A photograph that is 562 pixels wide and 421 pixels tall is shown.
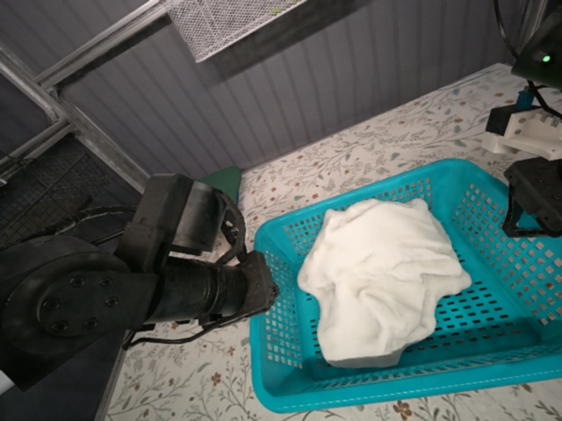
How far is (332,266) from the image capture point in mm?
319

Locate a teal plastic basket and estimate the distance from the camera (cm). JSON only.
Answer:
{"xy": [517, 356], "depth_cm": 20.5}

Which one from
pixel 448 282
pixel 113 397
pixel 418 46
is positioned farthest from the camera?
pixel 418 46

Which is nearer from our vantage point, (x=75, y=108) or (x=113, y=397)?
(x=113, y=397)

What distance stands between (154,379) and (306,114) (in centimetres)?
75.7

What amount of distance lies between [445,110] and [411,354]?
0.604 m

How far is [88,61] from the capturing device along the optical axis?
53.0 centimetres

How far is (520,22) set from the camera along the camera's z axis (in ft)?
1.871

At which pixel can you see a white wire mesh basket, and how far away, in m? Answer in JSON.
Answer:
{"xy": [289, 9], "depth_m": 0.427}

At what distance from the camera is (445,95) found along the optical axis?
0.625 m

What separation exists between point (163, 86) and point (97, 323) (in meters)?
0.667

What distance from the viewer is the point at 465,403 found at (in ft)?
0.853

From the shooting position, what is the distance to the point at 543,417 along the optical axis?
0.233 metres

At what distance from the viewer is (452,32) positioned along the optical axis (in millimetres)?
577

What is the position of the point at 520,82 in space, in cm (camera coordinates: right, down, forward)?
(58.5, -31.2, 54.3)

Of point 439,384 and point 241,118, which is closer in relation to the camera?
point 439,384

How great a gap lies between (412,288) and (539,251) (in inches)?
5.26

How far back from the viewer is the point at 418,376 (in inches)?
7.70

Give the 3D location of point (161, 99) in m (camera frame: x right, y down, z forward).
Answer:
(-0.342, -0.317, 0.634)
